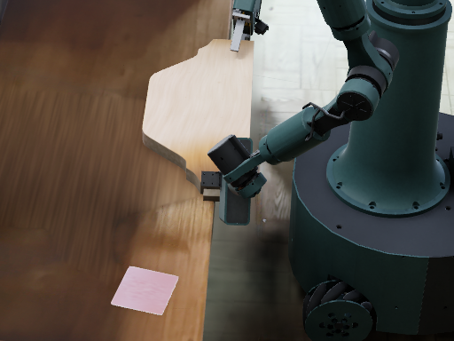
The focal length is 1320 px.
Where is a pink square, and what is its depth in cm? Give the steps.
Pixel: (143, 289)
Opposite edges: (119, 284), (170, 296)
Span in pixels = √((170 − 119)² + (296 − 284)²) = 52 px
Real span ≈ 9.1 cm
Depth = focal length × real span ÷ span in pixels = 1320 × 9.1 ÷ 52 = 231.0 cm
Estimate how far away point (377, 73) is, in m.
1.992
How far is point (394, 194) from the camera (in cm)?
258.5
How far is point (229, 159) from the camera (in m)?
2.161
